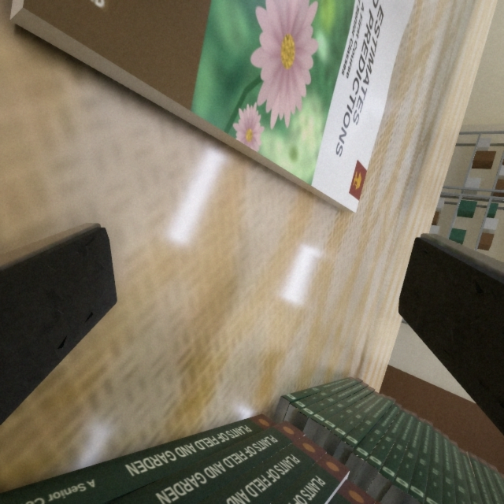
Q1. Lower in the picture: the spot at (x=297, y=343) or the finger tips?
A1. the spot at (x=297, y=343)

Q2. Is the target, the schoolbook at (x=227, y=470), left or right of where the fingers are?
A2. left

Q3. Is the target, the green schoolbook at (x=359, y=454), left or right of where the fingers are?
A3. right

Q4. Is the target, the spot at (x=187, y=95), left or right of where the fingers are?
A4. left

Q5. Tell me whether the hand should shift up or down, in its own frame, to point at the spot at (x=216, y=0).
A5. up

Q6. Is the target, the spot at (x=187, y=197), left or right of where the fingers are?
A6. left

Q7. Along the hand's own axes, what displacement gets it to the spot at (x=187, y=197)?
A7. left 3.4 cm, up 1.2 cm, forward 5.8 cm

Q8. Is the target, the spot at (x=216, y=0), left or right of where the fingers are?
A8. left

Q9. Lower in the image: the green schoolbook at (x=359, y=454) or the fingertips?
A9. the green schoolbook at (x=359, y=454)

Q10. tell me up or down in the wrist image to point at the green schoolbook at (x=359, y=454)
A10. down

